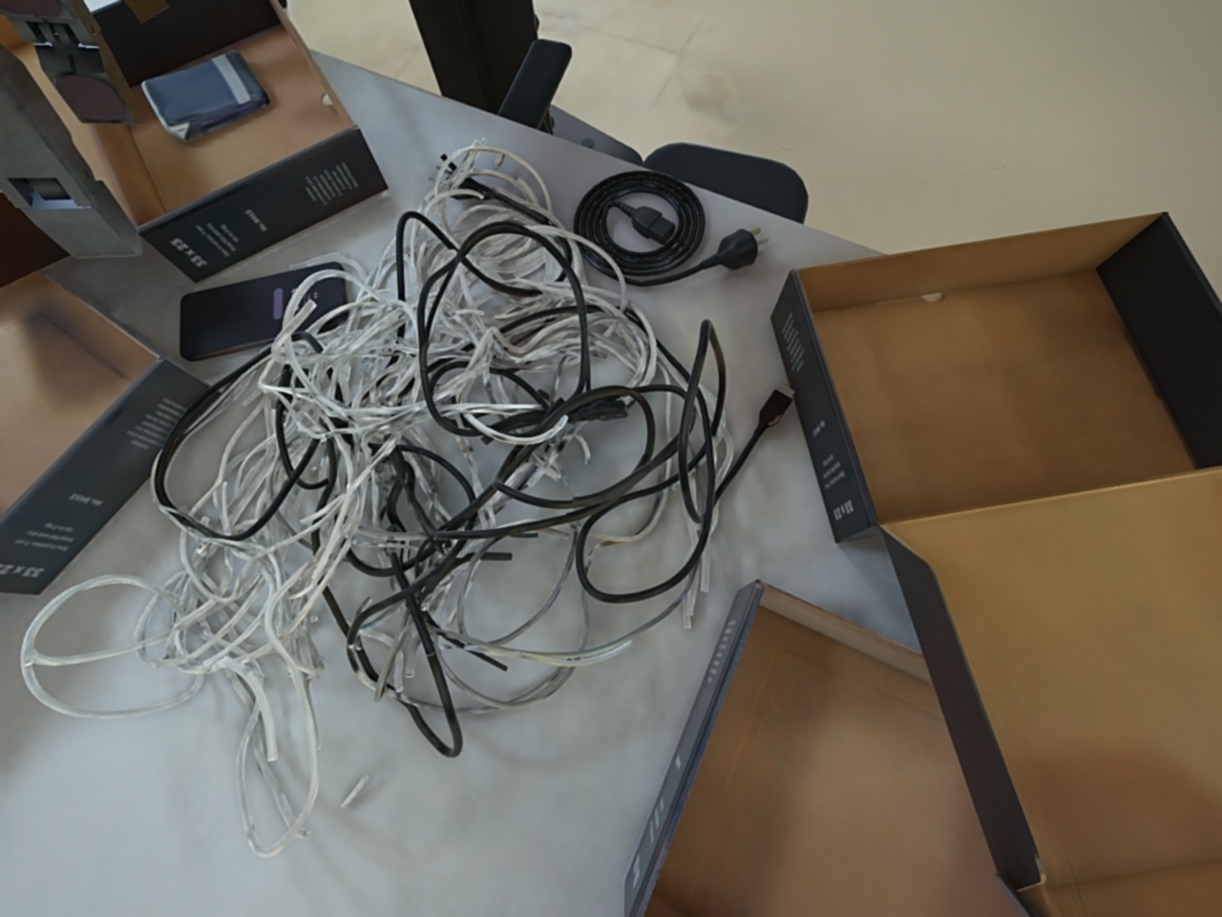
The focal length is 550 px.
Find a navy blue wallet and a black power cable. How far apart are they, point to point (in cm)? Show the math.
Navy blue wallet: pixel (201, 111), depth ≈ 64.3 cm
Black power cable: pixel (679, 192), depth ≈ 60.6 cm
Difference in the image plane ≈ 56.6 cm
Depth difference = 64.3 − 60.6 = 3.7 cm
Straight-line distance = √(difference in the image plane² + depth difference²) = √(56.6² + 3.7²) = 56.7 cm
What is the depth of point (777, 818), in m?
0.419
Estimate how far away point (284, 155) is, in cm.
64.7
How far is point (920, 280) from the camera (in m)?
0.529
